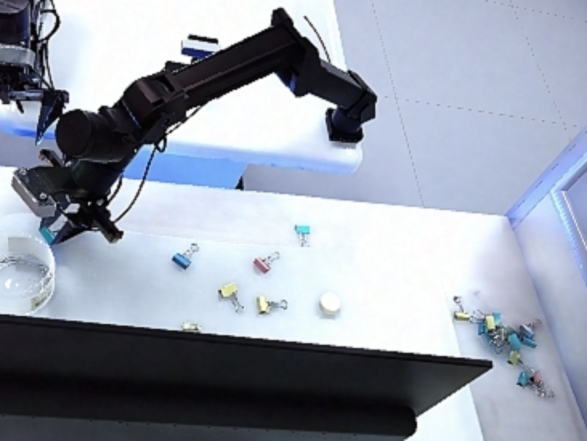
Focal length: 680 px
Of the round transparent plastic container near <23, 286> and the black monitor near <183, 401>, the one farther from the camera is the round transparent plastic container.
The point at <544, 368> lies at roughly 118.3 cm from the camera.
Of the point at <270, 283> and the point at <270, 138>, the one with the larger depth is the point at <270, 138>.
The point at <68, 250> lies at roughly 99.5 cm from the camera.
The camera is separated from the point at <414, 121> by 265.5 cm.
A string stretched from the black monitor near <183, 401> to the round transparent plastic container near <23, 286> would measure 43.2 cm.
Measured in 3D, the distance from the point at <485, 260> to the point at <270, 283> is 46.8 cm.
In camera coordinates, the point at <239, 28> has a depth of 147.3 cm.
